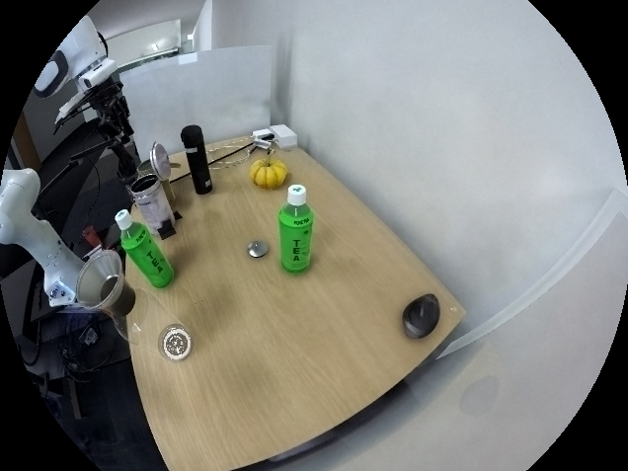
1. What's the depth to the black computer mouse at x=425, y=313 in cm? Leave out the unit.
39.8
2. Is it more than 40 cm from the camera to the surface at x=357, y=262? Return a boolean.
True
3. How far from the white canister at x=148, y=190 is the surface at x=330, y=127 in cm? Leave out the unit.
71.5
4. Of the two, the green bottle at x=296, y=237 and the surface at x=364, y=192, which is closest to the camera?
green bottle at x=296, y=237
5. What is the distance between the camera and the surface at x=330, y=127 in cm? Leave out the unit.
83.8
